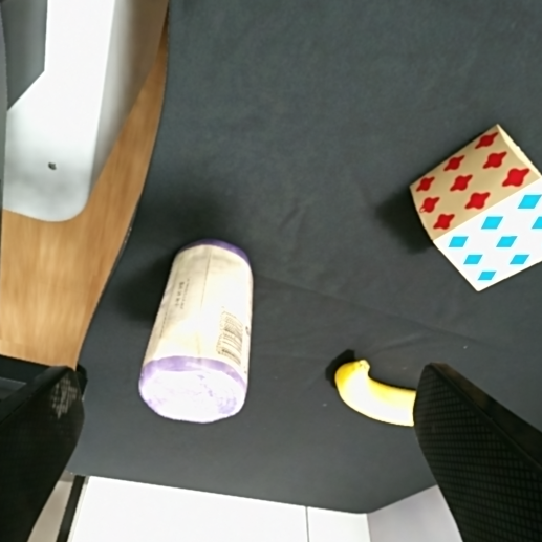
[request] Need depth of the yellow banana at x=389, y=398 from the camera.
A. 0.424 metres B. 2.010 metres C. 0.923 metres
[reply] A.
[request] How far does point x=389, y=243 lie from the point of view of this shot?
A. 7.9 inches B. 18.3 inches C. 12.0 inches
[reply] C.
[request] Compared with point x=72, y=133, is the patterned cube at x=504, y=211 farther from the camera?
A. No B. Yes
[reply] A.
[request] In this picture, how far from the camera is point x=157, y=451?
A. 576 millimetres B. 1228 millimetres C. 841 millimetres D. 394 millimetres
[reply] A.
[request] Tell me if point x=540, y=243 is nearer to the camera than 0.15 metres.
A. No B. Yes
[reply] A.
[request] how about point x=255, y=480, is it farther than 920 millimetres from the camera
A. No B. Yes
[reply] A.
